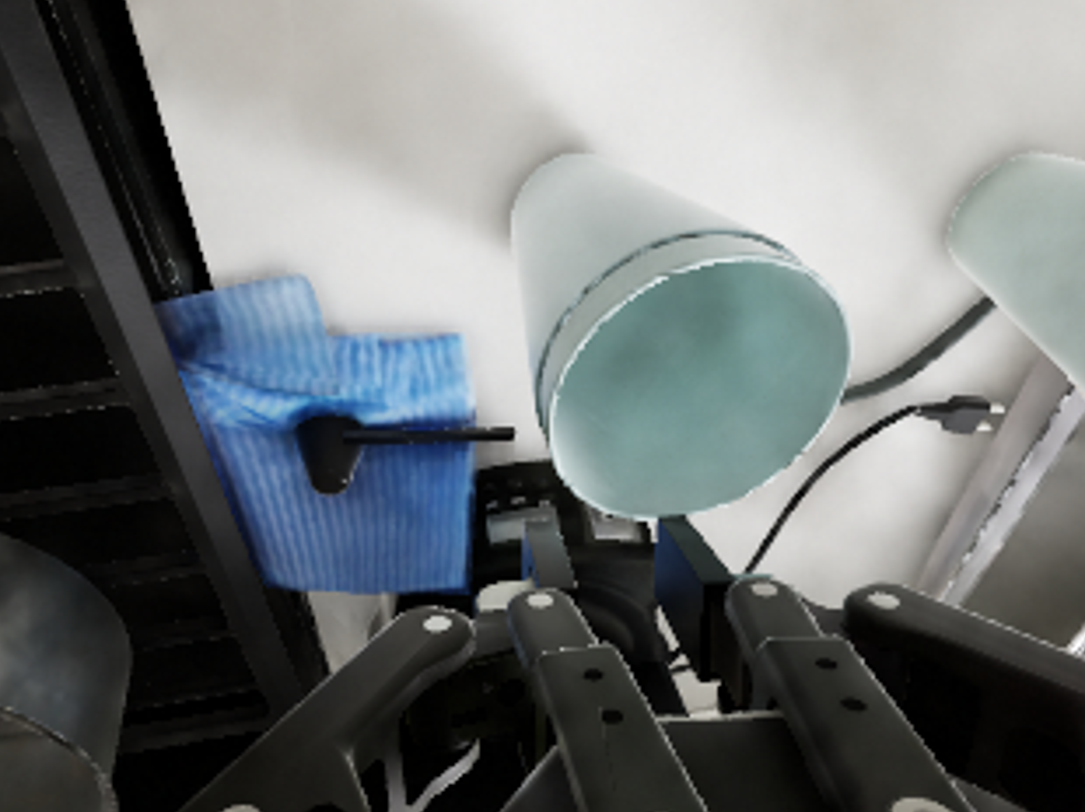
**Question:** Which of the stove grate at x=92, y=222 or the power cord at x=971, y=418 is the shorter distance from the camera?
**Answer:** stove grate

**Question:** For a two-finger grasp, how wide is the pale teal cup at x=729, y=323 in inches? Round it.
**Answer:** 3

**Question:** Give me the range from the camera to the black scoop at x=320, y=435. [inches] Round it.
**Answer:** 13

